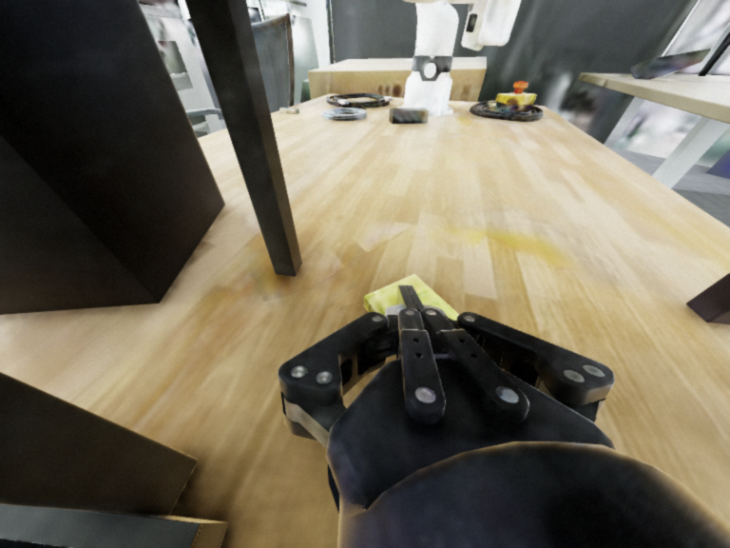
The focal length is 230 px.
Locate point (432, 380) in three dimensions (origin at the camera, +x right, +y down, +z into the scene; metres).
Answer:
(0.022, 0.035, 0.077)

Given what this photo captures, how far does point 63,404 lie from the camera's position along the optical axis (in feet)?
0.21

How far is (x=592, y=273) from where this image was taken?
0.23 m

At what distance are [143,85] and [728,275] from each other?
0.47m

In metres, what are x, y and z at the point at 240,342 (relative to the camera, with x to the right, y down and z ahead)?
(-0.090, 0.050, 0.169)

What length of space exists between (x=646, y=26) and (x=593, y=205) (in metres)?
1.58

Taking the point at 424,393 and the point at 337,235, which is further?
the point at 337,235

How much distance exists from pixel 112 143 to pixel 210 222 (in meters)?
0.12

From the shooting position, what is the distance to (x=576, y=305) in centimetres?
19.7

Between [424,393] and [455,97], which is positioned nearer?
[424,393]

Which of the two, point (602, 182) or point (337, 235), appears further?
point (602, 182)

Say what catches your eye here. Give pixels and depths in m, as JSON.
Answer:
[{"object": "grey cable coil", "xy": [341, 117], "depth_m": 0.676}, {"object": "black coiled cable", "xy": [384, 103], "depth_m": 0.856}, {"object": "dark adapter", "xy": [409, 113], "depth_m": 0.649}]

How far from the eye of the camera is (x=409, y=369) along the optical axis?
8.1 cm

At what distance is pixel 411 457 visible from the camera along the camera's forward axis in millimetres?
61

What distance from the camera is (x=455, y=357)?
9.1cm

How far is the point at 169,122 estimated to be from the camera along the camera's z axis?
0.709ft

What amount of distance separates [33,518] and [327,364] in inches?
4.69

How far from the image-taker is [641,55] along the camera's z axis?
1117 millimetres
